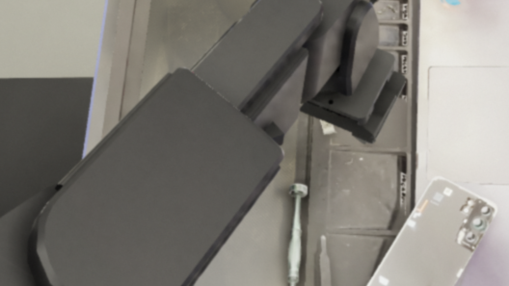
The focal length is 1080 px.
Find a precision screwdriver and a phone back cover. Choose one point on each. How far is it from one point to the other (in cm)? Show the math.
Precision screwdriver: pixel (300, 189), depth ≈ 98.0 cm
Phone back cover: pixel (441, 245), depth ≈ 96.5 cm
Offset in the image plane ≈ 13.5 cm
Depth offset = 98.0 - 96.5 = 1.5 cm
Distance = √(offset in the image plane² + depth offset²) = √(13.5² + 1.5²) = 13.6 cm
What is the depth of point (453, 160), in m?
1.000
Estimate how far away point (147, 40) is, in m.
1.059
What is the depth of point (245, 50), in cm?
69.3
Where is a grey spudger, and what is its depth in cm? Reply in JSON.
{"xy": [325, 263], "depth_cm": 96.0}
